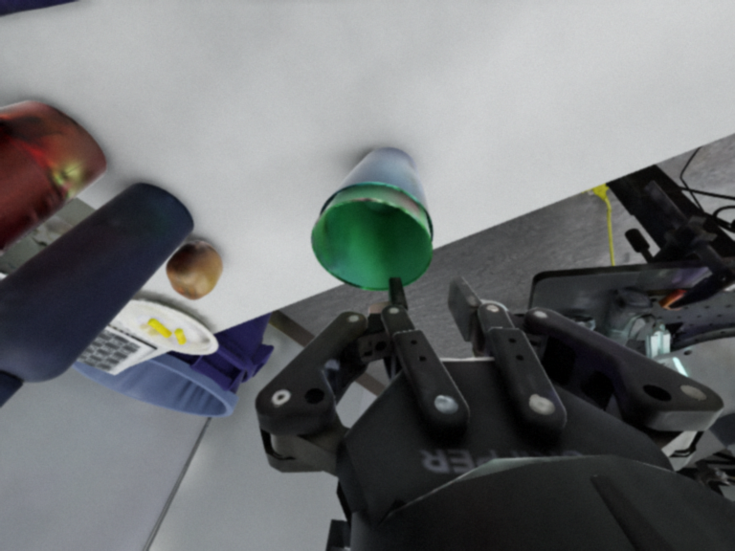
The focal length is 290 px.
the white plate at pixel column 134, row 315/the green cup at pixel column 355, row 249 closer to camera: The green cup
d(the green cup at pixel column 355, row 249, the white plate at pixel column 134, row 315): 20.4 inches
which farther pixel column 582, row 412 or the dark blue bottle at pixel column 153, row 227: The dark blue bottle at pixel column 153, row 227
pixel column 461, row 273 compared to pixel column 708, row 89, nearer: Pixel column 708, row 89
